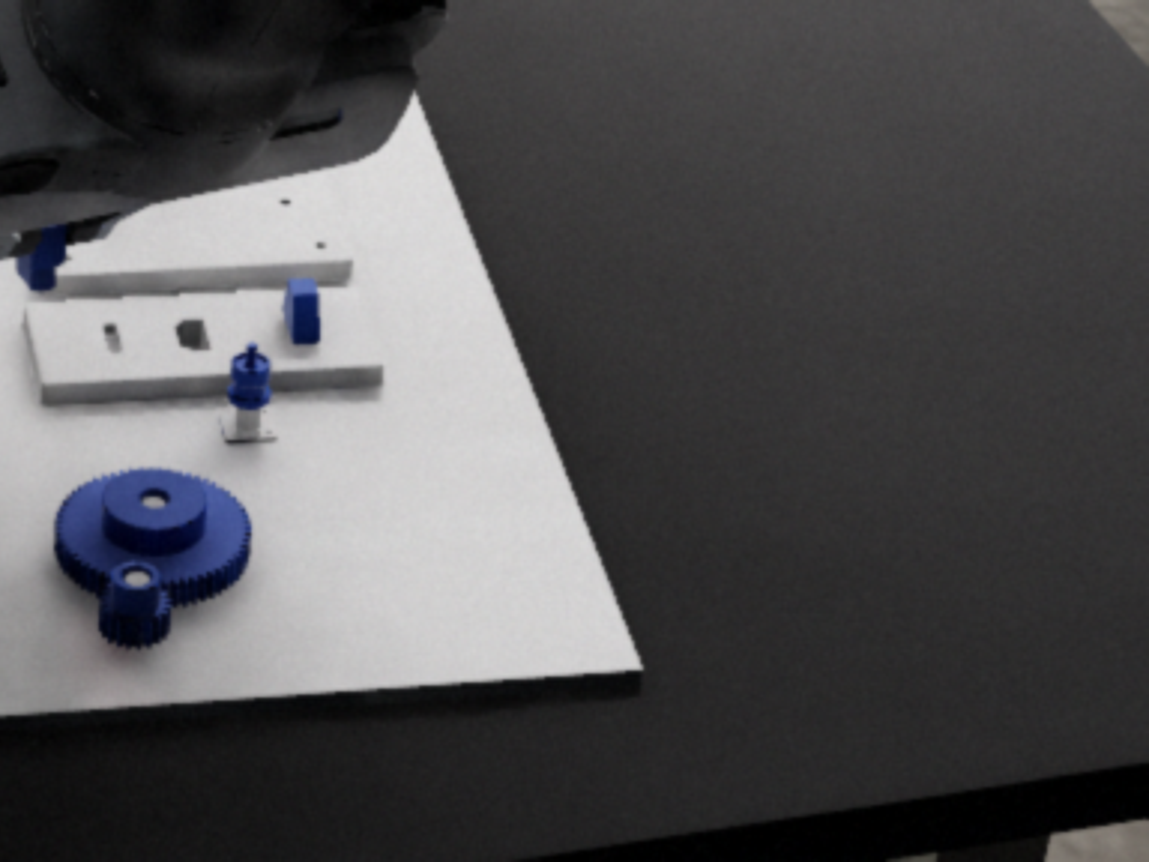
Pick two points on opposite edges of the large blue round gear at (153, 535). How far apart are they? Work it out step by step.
True size ≈ 6.3 cm
Endpoints: (54, 523), (250, 547)
Apparent size = √((250 - 54)² + (547 - 523)²) = 197 px
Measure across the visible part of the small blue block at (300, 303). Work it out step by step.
True size ≈ 2.2 cm
Endpoints: (300, 279), (300, 344)
Apparent size = 344 - 279 = 65 px
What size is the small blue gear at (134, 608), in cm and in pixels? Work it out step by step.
True size ≈ 2.6 cm
Endpoints: (134, 562), (134, 645)
Apparent size = 645 - 562 = 83 px
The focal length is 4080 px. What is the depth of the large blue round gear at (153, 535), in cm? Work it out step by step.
Depth = focal length × true size / apparent size = 4080 × 6.3 / 197 = 130.5 cm
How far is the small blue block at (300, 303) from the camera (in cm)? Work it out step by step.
Depth = focal length × true size / apparent size = 4080 × 2.2 / 65 = 138.1 cm
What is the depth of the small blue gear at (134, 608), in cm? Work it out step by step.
Depth = focal length × true size / apparent size = 4080 × 2.6 / 83 = 127.8 cm
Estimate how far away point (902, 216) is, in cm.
150.9
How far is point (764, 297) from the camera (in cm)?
145.8
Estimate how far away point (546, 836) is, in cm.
121.0
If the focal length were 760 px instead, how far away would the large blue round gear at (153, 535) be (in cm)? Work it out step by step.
Depth = focal length × true size / apparent size = 760 × 6.3 / 197 = 24.3 cm
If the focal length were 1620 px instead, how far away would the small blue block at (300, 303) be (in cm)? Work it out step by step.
Depth = focal length × true size / apparent size = 1620 × 2.2 / 65 = 54.8 cm
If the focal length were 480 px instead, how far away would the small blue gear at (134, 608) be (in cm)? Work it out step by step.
Depth = focal length × true size / apparent size = 480 × 2.6 / 83 = 15.0 cm
